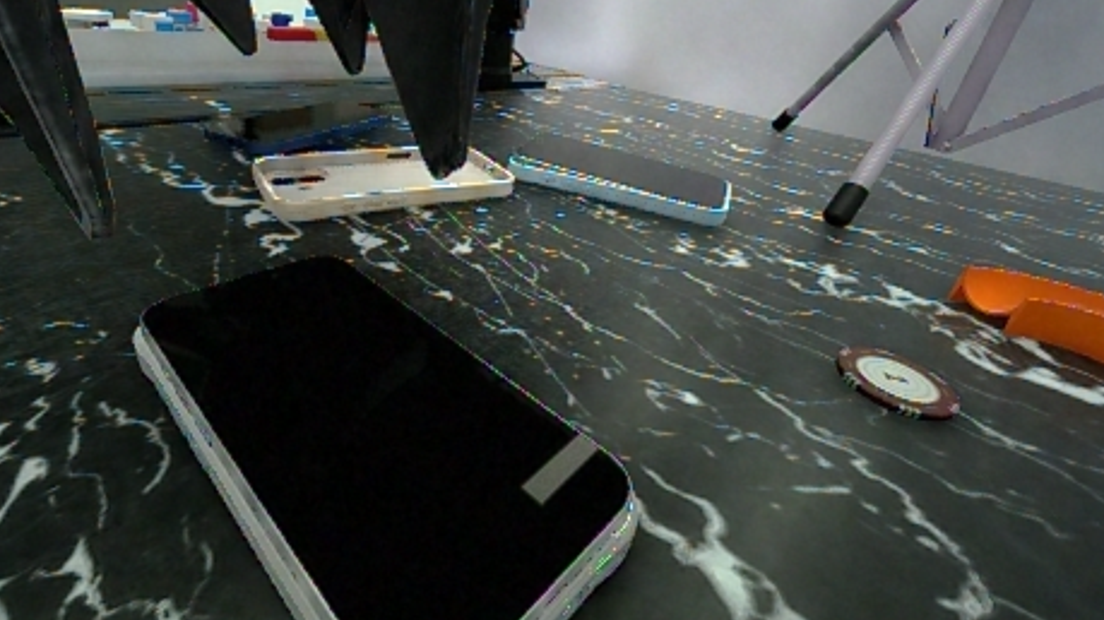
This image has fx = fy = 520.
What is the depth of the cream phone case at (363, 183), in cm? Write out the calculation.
Real span ≈ 15.8 cm
Edges: (260, 190), (512, 173)
Span in the image = √((512 − 260)² + (190 − 173)²) = 253 px
Depth = focal length × real span / span in the image = 520 × 15.8 / 253 = 32.5 cm
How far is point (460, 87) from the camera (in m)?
0.14
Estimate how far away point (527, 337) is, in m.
0.20
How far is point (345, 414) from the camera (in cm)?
13.3
